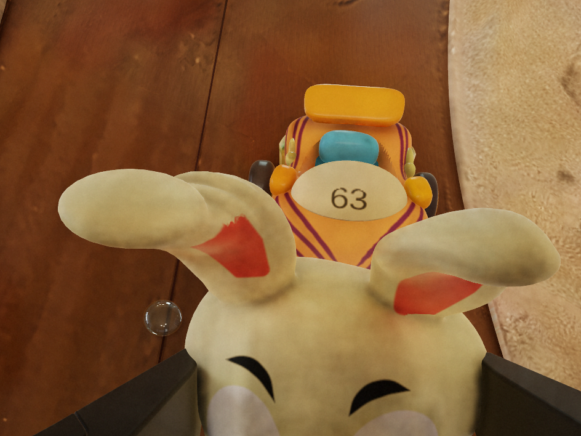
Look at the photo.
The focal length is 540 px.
Input: From this vantage point, how far off is the bunny toy at (359, 340)? (in metres) No need to be exact.
Output: 0.08
Input: distance from camera to the point at (58, 301)? (in metres) No need to be exact.
Output: 0.27
Input: Depth-wise, the point at (578, 373) or the point at (49, 2): which comes first?
Output: point at (578, 373)
Input: Depth comparison between the point at (32, 361) and the point at (251, 205): which is farther?
Output: point at (32, 361)
Input: Compare the point at (357, 233) with the point at (386, 65): which one is closer to the camera?
Output: point at (357, 233)
Input: What's the as-the-crow-flies distance from the point at (49, 2) to the point at (357, 233)? (in metres) No need to be exact.
Output: 0.32
